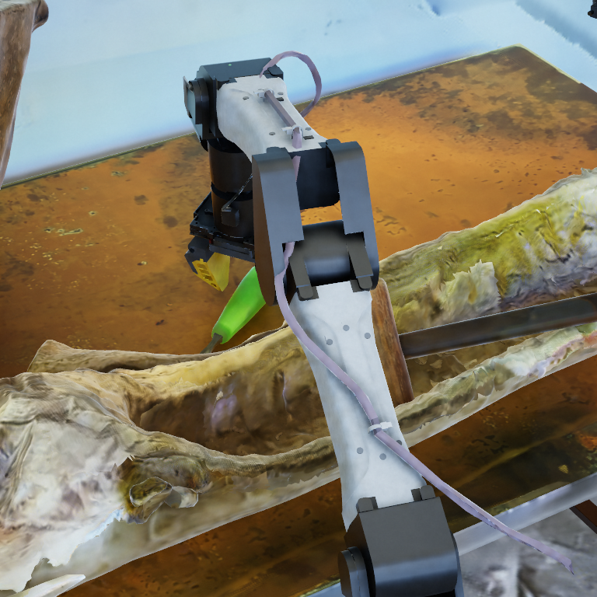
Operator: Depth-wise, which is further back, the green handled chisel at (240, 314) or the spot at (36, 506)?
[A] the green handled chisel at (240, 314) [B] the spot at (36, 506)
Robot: [A] the green handled chisel at (240, 314)
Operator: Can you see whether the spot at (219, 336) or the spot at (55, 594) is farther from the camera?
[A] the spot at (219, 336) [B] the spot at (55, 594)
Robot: [A] the spot at (219, 336)
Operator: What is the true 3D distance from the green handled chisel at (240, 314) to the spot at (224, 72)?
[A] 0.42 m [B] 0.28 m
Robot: [B] 0.28 m
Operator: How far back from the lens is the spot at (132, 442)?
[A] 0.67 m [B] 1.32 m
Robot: [B] 1.32 m
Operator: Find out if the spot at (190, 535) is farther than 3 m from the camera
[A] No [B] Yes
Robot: [A] No
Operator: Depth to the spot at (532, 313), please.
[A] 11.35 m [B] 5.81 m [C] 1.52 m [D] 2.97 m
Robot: [C] 1.52 m
